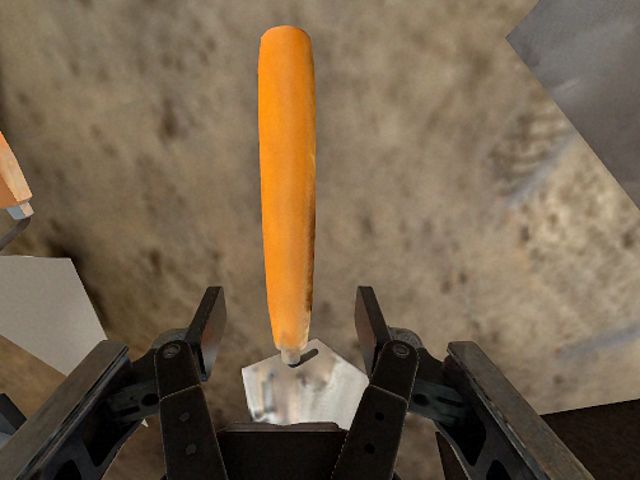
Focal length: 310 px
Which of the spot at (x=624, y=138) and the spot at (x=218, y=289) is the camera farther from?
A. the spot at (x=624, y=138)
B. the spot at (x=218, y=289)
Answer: A. the spot at (x=624, y=138)
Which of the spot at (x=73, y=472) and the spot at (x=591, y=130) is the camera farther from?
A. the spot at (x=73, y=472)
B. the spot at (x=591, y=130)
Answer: B. the spot at (x=591, y=130)
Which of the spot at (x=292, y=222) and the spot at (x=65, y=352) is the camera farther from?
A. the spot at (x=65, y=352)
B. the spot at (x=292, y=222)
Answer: A. the spot at (x=65, y=352)
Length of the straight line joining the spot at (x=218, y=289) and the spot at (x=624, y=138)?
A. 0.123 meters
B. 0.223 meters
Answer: B. 0.223 meters
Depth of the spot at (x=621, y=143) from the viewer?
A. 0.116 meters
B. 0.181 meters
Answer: B. 0.181 meters
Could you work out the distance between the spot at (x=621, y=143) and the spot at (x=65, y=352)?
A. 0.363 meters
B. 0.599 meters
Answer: A. 0.363 meters
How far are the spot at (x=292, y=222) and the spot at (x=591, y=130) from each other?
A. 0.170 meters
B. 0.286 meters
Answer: A. 0.170 meters
